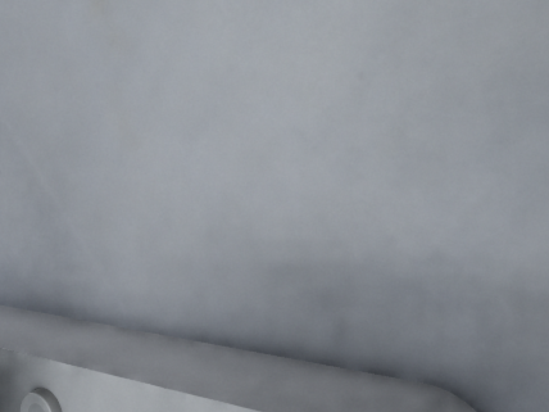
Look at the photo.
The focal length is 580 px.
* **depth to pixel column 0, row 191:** 0.21m.
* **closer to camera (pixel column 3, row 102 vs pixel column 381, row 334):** Pixel column 381, row 334.
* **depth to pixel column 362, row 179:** 0.14m.
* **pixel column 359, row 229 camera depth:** 0.14m.
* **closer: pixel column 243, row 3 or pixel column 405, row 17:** Pixel column 405, row 17.
